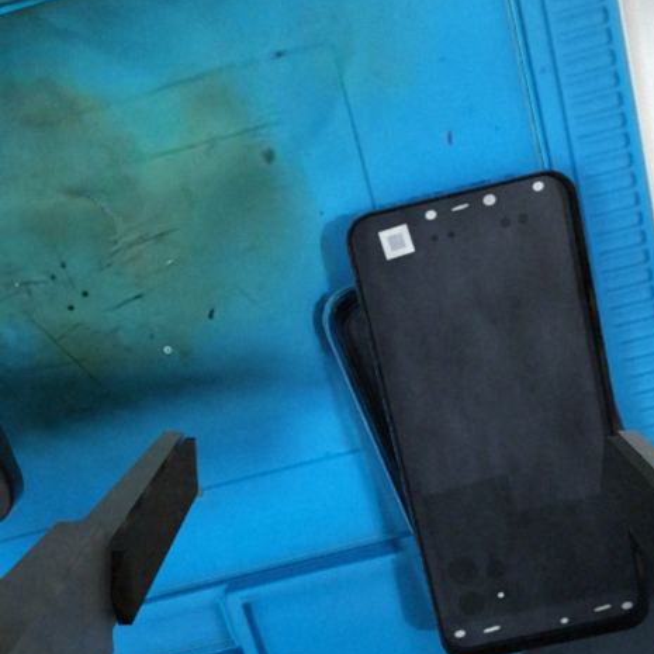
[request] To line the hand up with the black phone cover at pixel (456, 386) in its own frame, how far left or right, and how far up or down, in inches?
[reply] 1.0 inches right, then 0.5 inches down
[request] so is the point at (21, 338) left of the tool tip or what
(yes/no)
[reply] Yes
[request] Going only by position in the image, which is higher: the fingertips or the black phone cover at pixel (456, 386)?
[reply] The black phone cover at pixel (456, 386)
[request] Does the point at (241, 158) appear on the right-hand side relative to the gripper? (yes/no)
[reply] No
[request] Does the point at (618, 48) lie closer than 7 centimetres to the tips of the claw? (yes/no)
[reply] No
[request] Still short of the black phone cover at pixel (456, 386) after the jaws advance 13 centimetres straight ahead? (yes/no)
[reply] No
